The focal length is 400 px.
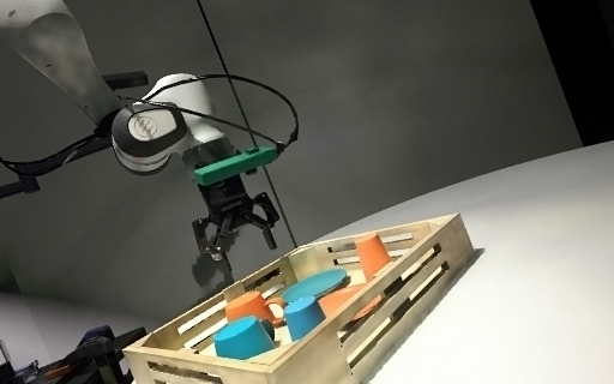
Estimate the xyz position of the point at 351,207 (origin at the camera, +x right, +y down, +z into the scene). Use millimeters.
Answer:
(149, 50, 1338)

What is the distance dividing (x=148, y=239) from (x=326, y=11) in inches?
39.12

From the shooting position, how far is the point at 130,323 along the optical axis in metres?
1.491

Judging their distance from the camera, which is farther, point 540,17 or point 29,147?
point 29,147

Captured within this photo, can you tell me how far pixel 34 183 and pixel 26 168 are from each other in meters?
0.038

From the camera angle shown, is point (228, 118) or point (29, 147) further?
point (29, 147)

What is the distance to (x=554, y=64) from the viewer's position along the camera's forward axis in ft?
3.973

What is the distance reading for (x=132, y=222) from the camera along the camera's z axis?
144.9 cm

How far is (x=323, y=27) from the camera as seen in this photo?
1.293m

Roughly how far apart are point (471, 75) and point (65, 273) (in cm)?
158.5

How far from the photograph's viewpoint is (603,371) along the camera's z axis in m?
0.215

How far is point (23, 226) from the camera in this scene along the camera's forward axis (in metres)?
1.510

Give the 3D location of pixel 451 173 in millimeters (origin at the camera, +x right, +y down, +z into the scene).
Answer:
(461, -59, 1284)

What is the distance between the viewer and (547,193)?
1.918 feet

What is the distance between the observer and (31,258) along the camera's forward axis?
59.81 inches

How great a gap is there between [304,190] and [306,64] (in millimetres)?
412

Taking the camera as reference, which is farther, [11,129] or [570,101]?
[11,129]
